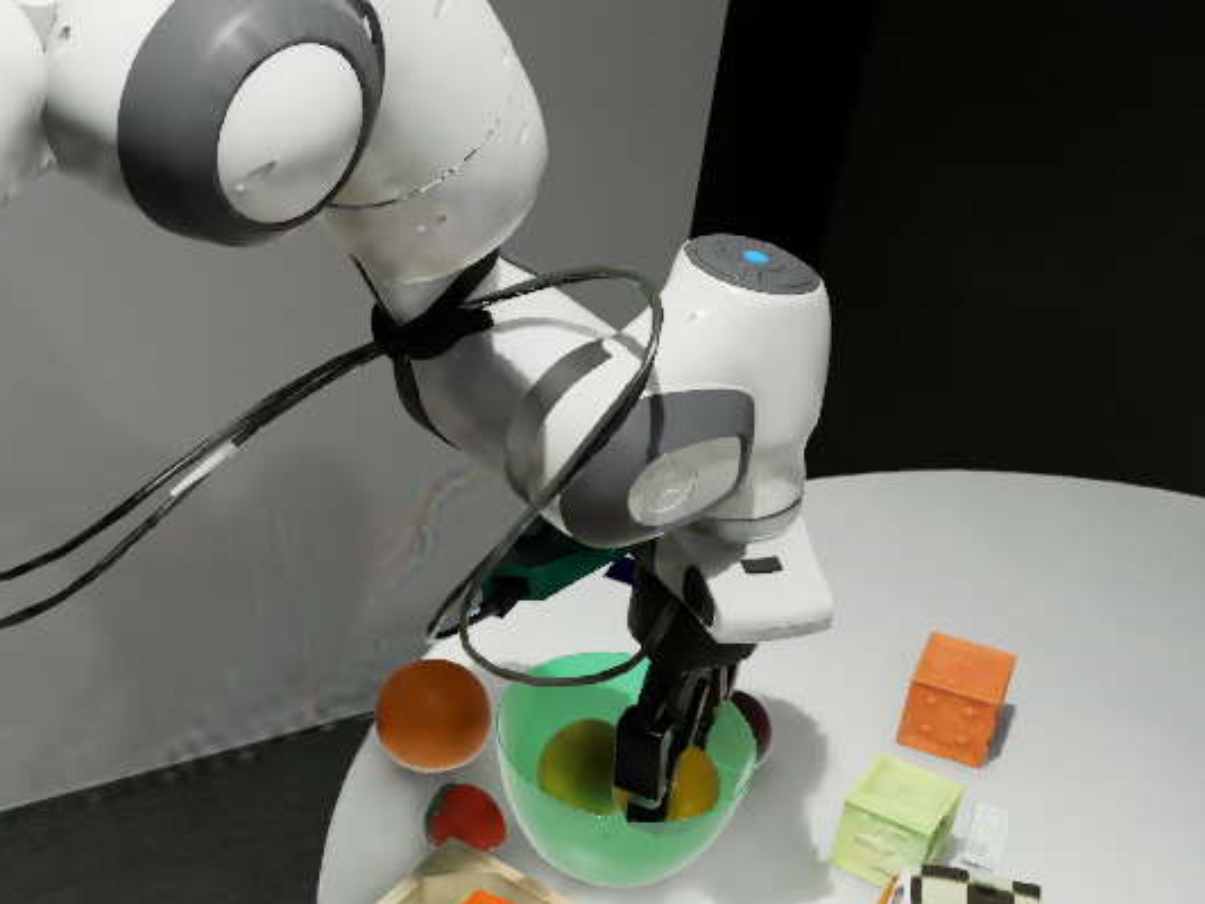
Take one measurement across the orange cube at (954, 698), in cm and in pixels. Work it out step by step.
True size ≈ 7.4 cm
Opposite edges: (937, 756), (971, 643)
Size in the image = √((971 − 937)² + (756 − 643)²) = 118 px
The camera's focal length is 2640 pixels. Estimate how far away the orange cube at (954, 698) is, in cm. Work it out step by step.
Depth = focal length × true size ÷ size in the image = 2640 × 7.4 ÷ 118 = 165.6 cm
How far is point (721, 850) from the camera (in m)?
1.583
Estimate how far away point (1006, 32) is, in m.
2.318
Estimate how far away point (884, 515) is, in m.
1.859
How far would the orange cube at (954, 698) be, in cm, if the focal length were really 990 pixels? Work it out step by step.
Depth = focal length × true size ÷ size in the image = 990 × 7.4 ÷ 118 = 62.1 cm
